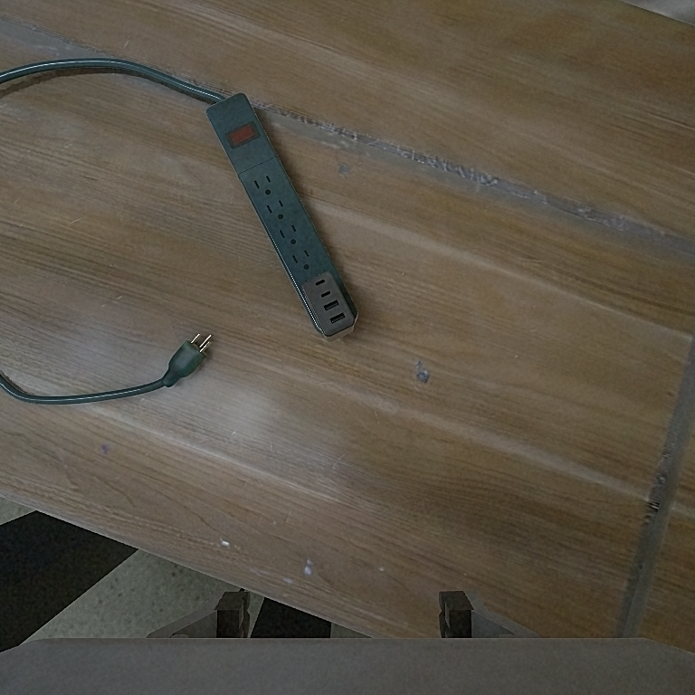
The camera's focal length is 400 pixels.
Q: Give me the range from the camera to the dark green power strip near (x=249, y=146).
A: Somewhere near 40.1 centimeters.
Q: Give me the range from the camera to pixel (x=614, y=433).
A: Somewhere near 41.2 centimeters.
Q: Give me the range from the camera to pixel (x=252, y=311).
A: Somewhere near 42.0 centimeters.
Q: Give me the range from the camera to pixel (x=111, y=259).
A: Somewhere near 42.3 centimeters.
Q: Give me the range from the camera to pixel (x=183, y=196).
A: Somewhere near 43.1 centimeters.
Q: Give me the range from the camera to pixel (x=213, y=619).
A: Somewhere near 14.7 centimeters.
